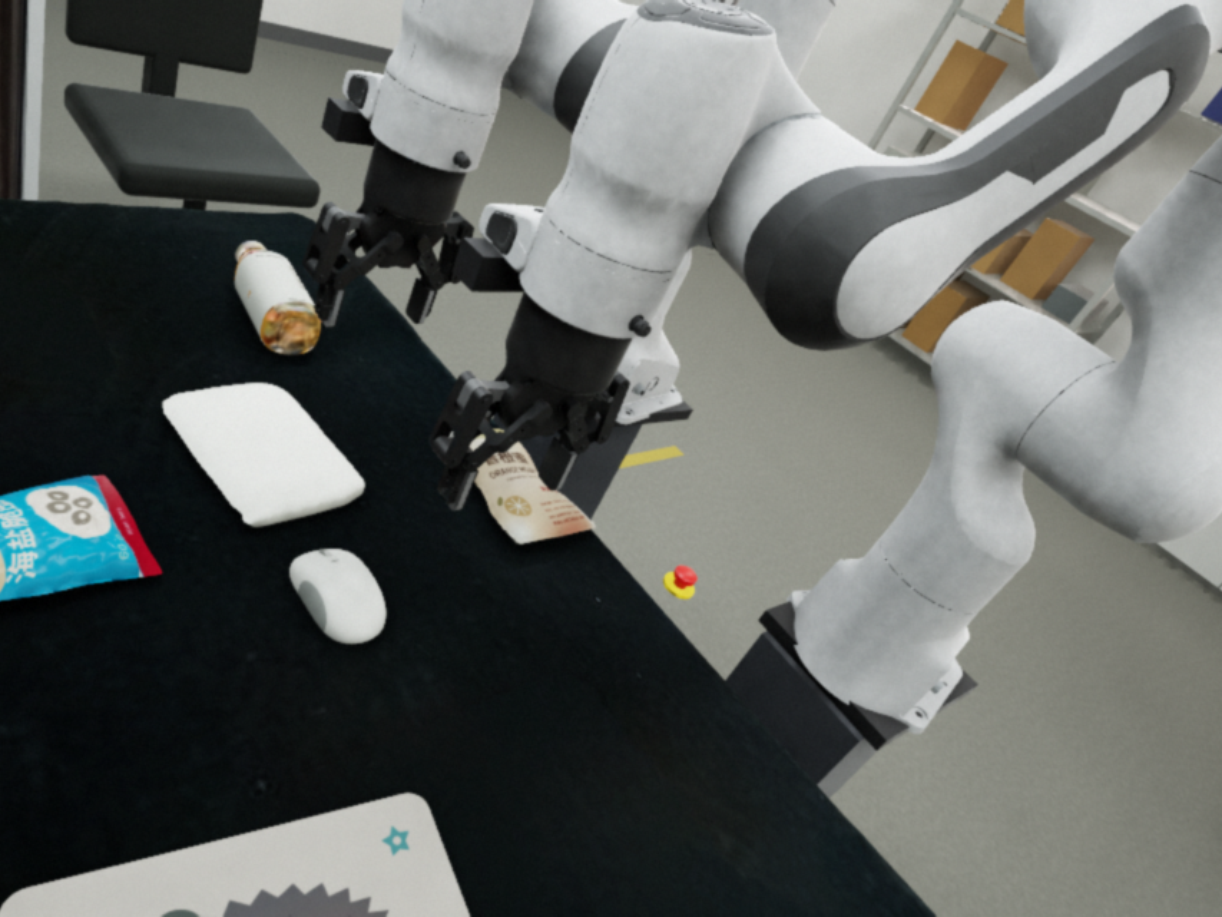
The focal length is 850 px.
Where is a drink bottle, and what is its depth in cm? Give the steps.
Pixel: (254, 281)
Edges: (249, 315), (303, 286)
Size in pixels = √((303 − 249)² + (315 − 286)²) = 61 px
Physical size ≈ 7.0 cm
Distance from the camera = focal length × physical size / size in pixels = 850 × 7.0 / 61 = 97.5 cm
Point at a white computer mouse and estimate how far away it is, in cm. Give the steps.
Pixel: (353, 586)
Edges: (310, 613), (372, 574)
Size in pixels = √((372 − 310)² + (613 − 574)²) = 73 px
Physical size ≈ 5.9 cm
Distance from the camera = focal length × physical size / size in pixels = 850 × 5.9 / 73 = 68.7 cm
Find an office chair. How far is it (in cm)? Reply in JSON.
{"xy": [232, 151], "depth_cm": 191.3}
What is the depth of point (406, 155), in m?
0.63
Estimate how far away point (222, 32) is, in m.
2.02
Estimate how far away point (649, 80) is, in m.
0.43
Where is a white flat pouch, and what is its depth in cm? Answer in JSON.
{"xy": [242, 429], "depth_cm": 82.7}
